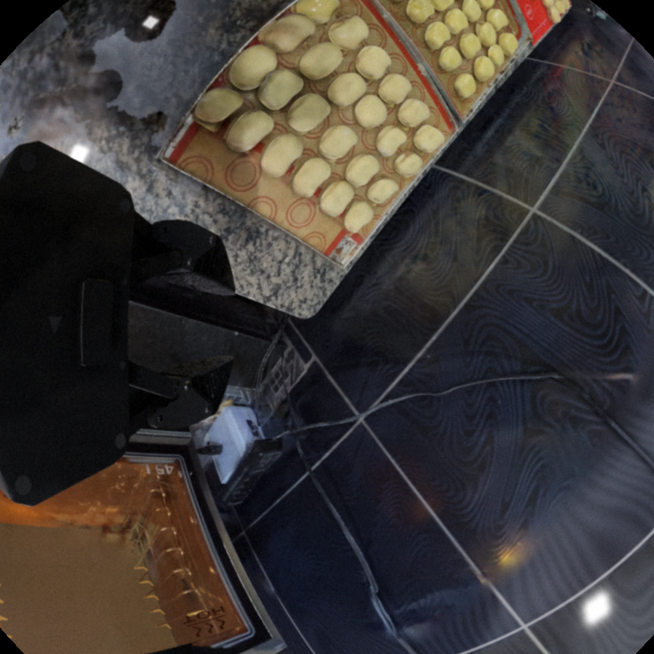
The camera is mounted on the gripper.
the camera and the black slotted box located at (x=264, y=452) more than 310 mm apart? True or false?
True.

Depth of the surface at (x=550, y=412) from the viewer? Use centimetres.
It's roughly 29.8 cm from the lens.

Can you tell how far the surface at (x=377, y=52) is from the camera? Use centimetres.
Looks like 27.5 cm.

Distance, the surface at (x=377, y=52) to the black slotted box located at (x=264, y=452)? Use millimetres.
About 660 mm, straight-line.

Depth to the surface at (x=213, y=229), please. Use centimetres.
The surface at (x=213, y=229) sits about 36.9 cm away.

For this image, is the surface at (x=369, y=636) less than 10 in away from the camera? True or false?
False.

